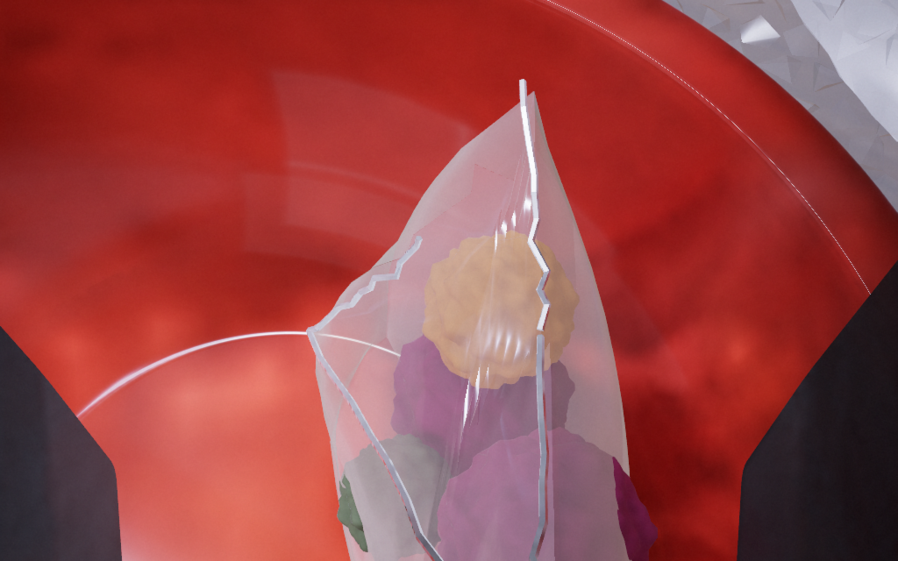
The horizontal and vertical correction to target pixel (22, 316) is 6 centimetres left and 0 centimetres up.
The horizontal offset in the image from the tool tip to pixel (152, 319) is 4 centimetres left.
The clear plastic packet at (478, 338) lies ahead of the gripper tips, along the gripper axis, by 1 centimetre.
